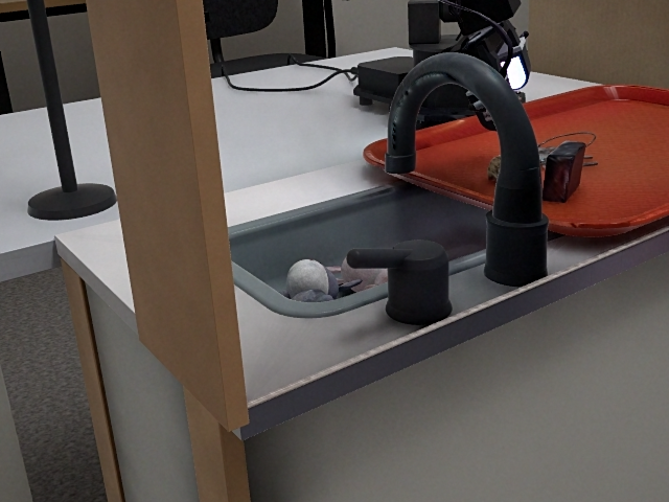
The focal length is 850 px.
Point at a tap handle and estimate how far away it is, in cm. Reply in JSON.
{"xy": [415, 269], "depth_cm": 50.4}
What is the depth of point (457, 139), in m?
0.869
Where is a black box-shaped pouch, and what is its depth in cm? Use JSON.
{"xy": [572, 162], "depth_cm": 66.8}
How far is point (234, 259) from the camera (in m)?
0.674
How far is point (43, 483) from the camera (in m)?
1.586
